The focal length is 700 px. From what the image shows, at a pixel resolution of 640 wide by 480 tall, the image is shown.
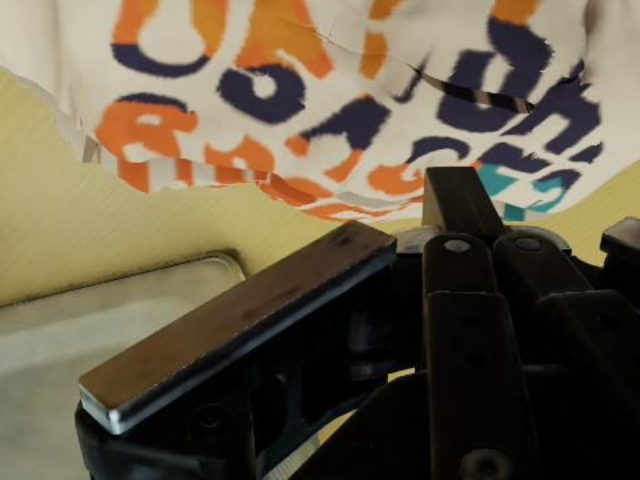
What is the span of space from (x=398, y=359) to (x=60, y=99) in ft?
0.489

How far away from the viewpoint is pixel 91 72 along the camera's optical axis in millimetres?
201

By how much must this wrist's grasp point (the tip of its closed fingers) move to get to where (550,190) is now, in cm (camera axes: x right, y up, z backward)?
(5.4, 1.0, -8.8)

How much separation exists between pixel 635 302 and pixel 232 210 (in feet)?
0.887

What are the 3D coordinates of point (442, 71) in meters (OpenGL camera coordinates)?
(0.034, 0.048, -0.199)

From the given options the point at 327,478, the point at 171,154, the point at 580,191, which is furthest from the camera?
the point at 580,191

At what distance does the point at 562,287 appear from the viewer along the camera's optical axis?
113mm

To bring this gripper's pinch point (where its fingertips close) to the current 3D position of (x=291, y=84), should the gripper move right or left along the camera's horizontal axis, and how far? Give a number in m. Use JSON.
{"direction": "left", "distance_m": 0.040}

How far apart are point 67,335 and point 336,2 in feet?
0.849

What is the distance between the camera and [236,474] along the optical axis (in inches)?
3.35

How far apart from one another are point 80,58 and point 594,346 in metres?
0.162

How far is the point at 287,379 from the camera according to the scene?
0.358ft

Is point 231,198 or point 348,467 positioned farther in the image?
point 231,198

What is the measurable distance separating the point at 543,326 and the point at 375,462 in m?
0.037

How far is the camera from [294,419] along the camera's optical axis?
0.115 meters

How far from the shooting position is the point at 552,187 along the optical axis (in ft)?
0.846

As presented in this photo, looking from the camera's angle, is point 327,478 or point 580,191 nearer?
point 327,478

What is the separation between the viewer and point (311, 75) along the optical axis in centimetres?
21.2

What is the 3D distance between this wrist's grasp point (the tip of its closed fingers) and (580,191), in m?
0.112

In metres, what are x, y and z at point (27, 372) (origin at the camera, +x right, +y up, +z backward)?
(-0.151, -0.068, -0.360)

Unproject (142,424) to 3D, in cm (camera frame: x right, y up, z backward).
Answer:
(-2.2, -2.3, -8.7)

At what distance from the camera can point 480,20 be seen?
0.586 feet

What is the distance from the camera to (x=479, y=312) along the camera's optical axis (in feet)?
0.328

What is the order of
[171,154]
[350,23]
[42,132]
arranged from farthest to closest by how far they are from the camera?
[42,132], [171,154], [350,23]

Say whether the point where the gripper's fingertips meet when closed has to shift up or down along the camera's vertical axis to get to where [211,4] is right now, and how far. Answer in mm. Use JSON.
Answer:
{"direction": "up", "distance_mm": 55}

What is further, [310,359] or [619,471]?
[310,359]

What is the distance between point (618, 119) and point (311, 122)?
9.5 cm
